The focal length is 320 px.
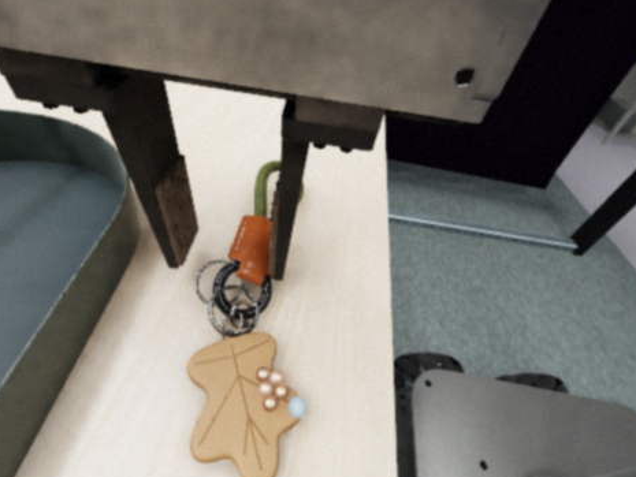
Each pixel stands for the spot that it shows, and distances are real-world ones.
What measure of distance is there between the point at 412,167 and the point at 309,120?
1.829 m

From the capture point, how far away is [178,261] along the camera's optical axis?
14.4 centimetres

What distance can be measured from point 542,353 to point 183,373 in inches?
49.29

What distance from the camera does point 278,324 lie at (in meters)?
0.148

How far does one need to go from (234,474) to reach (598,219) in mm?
1744

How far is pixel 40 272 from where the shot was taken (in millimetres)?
148

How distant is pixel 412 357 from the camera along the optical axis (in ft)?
2.572

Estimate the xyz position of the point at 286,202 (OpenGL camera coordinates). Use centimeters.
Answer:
(-1.1, 1.3, -11.4)

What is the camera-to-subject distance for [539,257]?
4.548 feet

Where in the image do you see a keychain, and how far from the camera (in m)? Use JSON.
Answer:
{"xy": [226, 421], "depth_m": 0.112}

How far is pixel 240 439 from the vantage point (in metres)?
0.109

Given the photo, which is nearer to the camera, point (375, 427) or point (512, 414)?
point (375, 427)

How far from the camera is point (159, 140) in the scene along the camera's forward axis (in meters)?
0.112

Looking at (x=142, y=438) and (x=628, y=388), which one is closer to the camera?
(x=142, y=438)

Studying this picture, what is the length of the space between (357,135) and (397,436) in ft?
2.395

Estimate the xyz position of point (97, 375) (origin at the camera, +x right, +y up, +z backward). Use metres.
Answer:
(-0.084, -0.052, -0.123)

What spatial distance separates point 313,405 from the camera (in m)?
0.125

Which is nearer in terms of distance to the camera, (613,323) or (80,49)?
(80,49)
